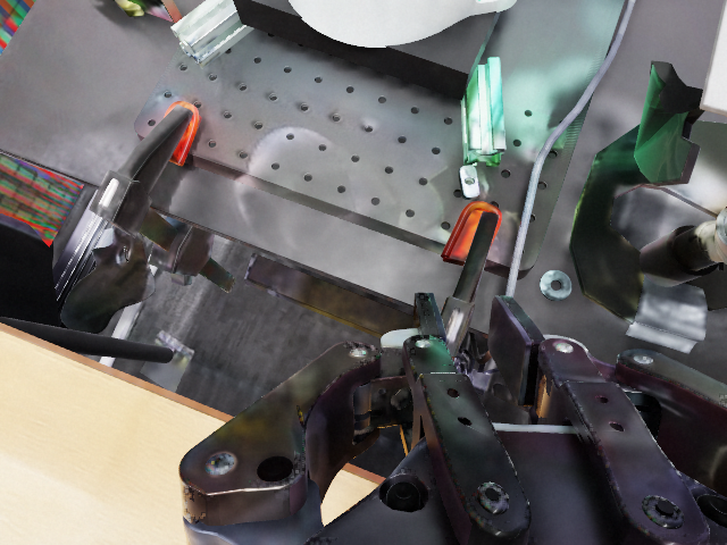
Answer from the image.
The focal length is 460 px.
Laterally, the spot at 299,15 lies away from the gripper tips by 8.6 cm left.
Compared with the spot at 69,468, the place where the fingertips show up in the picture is higher.
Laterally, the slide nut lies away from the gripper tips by 2.9 cm right.
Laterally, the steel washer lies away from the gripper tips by 8.0 cm right.
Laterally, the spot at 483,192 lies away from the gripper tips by 4.0 cm right.
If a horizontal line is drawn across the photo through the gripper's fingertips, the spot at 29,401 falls below it.
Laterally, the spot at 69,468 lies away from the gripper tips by 21.8 cm left.
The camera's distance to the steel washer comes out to 30.9 cm.
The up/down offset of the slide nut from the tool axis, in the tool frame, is 1.9 cm up.
